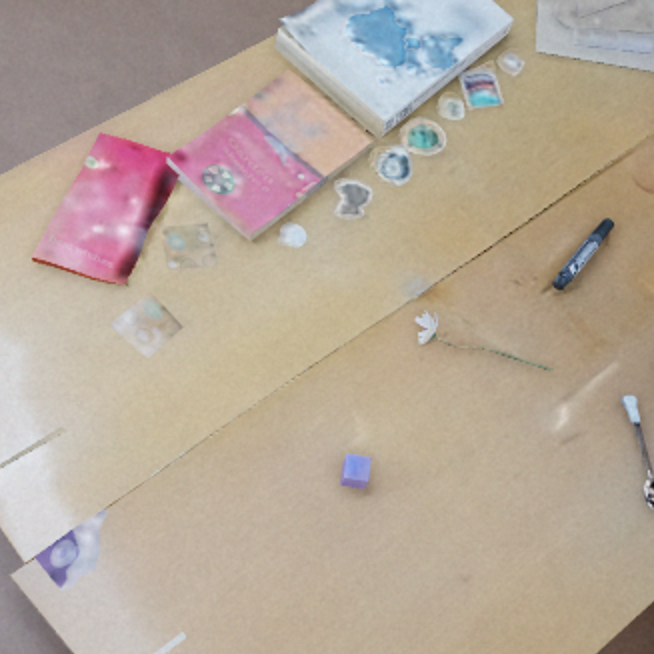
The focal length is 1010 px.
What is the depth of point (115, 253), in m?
1.248
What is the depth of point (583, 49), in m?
1.470
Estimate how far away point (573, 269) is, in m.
1.290
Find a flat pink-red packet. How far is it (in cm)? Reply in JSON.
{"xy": [97, 233], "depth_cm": 125.5}
